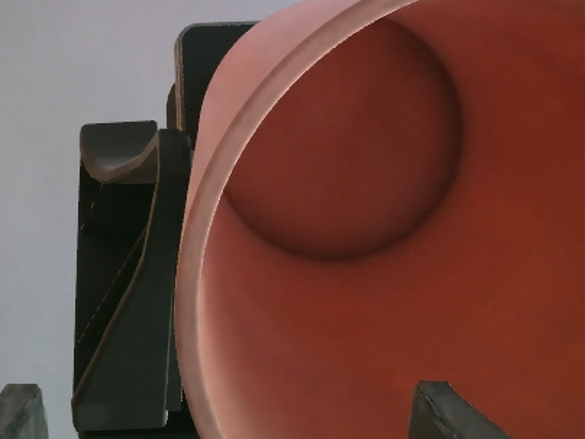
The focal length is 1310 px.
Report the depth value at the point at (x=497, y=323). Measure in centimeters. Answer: Approximately 24.5cm.
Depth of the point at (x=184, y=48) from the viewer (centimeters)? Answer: Roughly 39.7cm from the viewpoint.
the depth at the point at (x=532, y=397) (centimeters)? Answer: 22.2cm from the camera.
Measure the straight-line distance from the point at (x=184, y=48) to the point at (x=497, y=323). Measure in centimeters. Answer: They're about 18.2cm apart.
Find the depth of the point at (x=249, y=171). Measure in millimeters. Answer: Close to 286mm.
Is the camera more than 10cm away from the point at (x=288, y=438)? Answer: yep
